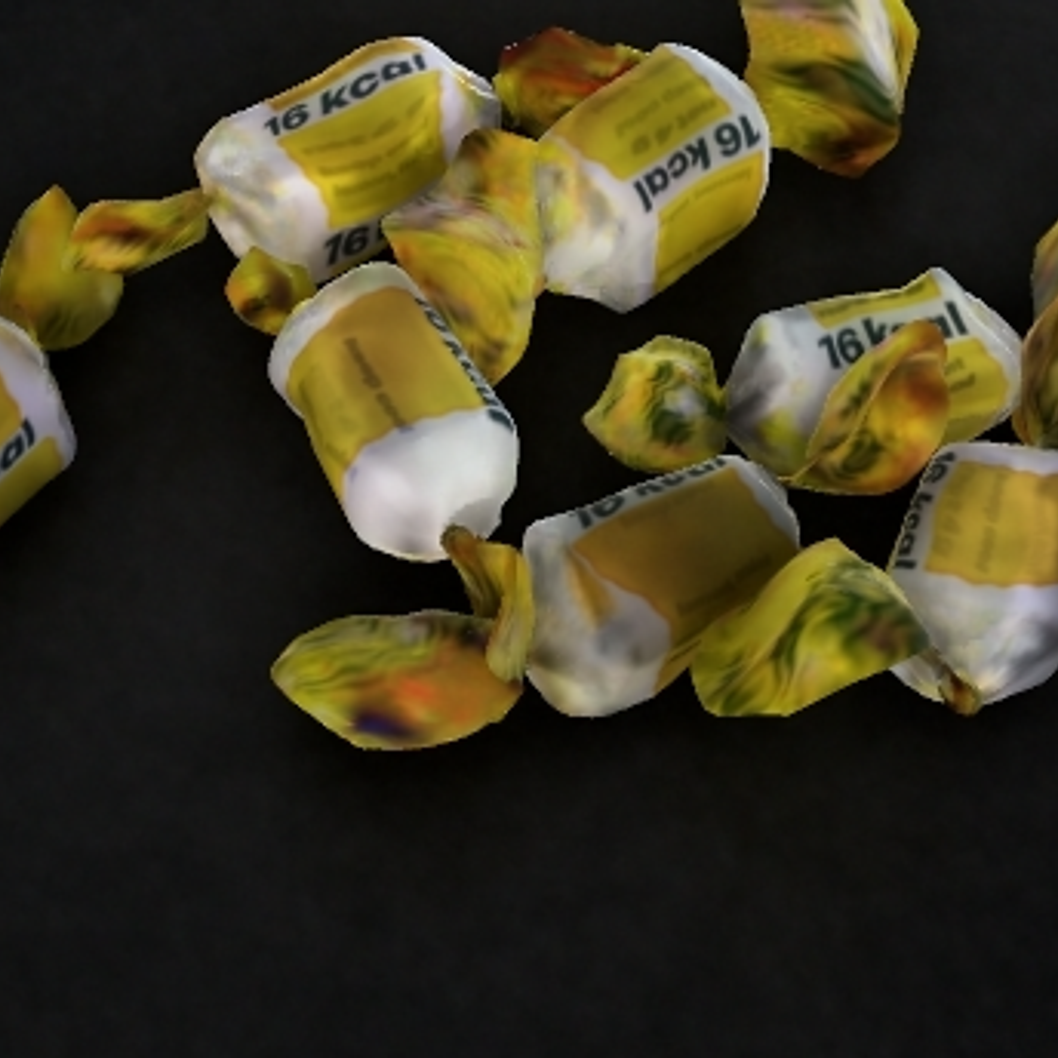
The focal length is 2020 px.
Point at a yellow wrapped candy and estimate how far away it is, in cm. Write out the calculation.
Position in the image: (681, 146)
Endpoints: (620, 77), (716, 249)
Apparent size = √((716 - 620)² + (249 - 77)²) = 197 px
Actual size ≈ 1.7 cm
Distance = focal length · actual size / apparent size = 2020 · 1.7 / 197 = 17.4 cm
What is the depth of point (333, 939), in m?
0.154
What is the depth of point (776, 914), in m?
0.156
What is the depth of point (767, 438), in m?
0.167
